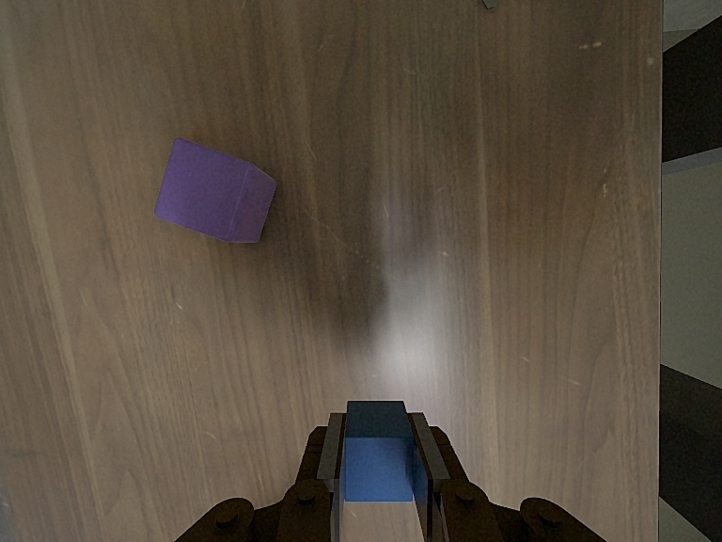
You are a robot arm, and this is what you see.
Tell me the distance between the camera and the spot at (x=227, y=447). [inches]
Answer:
7.8
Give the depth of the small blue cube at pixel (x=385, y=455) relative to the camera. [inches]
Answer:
4.0
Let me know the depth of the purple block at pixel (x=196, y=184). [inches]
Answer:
5.6
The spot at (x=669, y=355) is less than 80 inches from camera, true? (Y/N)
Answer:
Y
